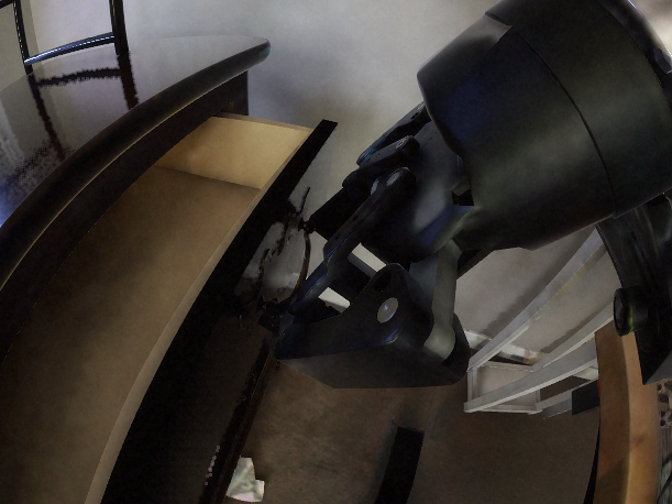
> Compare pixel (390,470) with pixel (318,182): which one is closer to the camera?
pixel (318,182)
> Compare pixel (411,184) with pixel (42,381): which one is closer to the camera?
pixel (411,184)
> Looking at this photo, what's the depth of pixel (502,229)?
66 mm
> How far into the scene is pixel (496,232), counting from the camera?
67 mm
